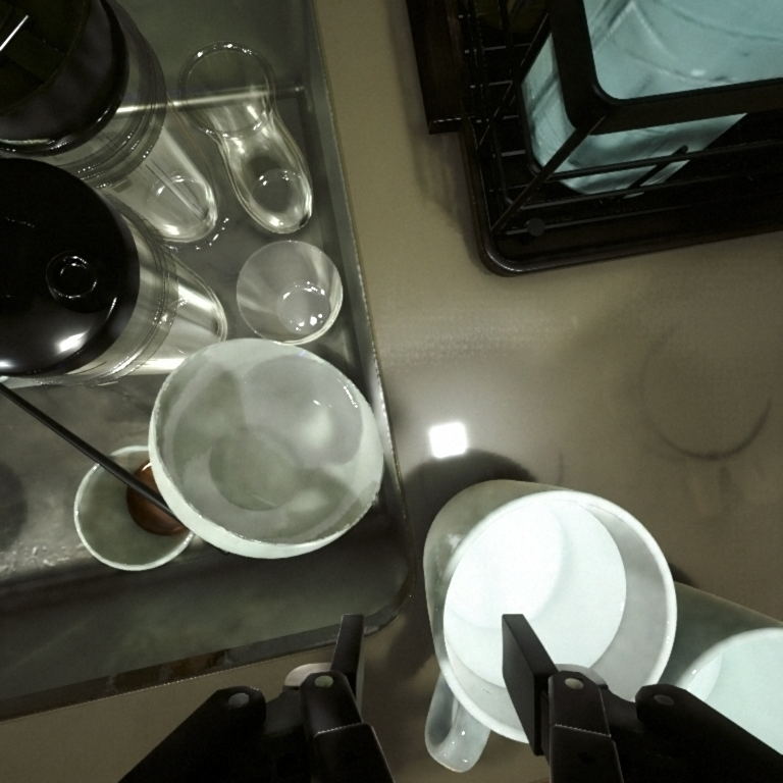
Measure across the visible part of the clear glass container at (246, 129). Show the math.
True size ≈ 14.4 cm
Edges: (204, 44), (296, 229)
Apparent size = √((296 − 204)² + (229 − 44)²) = 207 px
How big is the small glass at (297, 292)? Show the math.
True size ≈ 7.6 cm
Edges: (236, 292), (342, 292)
Apparent size = 342 − 236 = 106 px
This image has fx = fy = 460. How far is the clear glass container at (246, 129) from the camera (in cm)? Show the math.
Depth = focal length × true size / apparent size = 460 × 14.4 / 207 = 32.0 cm
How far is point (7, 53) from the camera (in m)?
0.202
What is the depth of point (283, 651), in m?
0.229
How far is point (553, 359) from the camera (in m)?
0.240
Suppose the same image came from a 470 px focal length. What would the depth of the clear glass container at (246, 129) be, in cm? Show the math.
Depth = focal length × true size / apparent size = 470 × 14.4 / 207 = 32.7 cm
